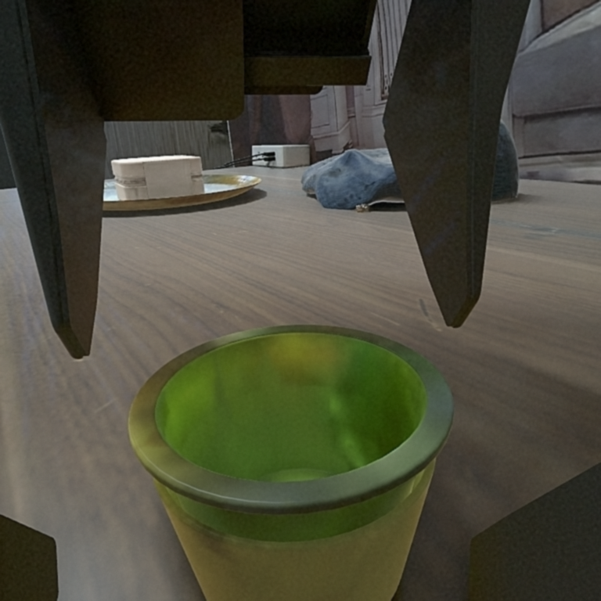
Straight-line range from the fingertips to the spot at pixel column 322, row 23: 5.6 inches.
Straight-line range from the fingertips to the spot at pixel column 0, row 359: 6.1 inches.
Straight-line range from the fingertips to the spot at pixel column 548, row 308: 7.1 inches.
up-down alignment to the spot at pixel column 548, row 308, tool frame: Up by 1.3 inches.
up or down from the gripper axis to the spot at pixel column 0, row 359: Up.
